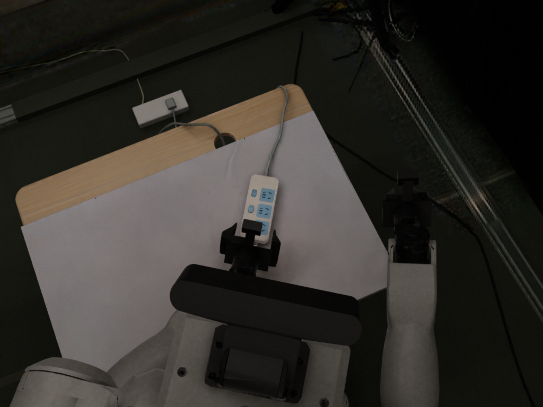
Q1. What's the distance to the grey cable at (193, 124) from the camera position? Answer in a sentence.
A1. In camera coordinates, the grey cable at (193, 124) has a depth of 5.4 ft.

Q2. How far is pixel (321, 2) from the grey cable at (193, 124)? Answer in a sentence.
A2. The 3D distance between pixel (321, 2) and the grey cable at (193, 124) comes to 3.8 ft.

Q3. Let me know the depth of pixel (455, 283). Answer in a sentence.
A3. The distance from the camera to pixel (455, 283) comes out to 7.2 ft.

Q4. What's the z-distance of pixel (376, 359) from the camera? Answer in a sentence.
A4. The estimated depth of pixel (376, 359) from the camera is 6.9 ft.

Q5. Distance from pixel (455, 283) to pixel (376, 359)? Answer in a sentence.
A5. The actual distance between pixel (376, 359) and pixel (455, 283) is close to 1.3 ft.

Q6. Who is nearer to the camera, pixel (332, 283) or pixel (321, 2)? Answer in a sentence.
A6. Between pixel (332, 283) and pixel (321, 2), the lens is nearest to pixel (332, 283).

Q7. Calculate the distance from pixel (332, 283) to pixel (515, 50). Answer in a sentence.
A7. A string stretched from pixel (332, 283) to pixel (515, 50) would measure 3.5 ft.

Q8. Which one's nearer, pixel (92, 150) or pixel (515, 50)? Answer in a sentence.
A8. Depth-wise, of pixel (92, 150) and pixel (515, 50), the nearer is pixel (515, 50).

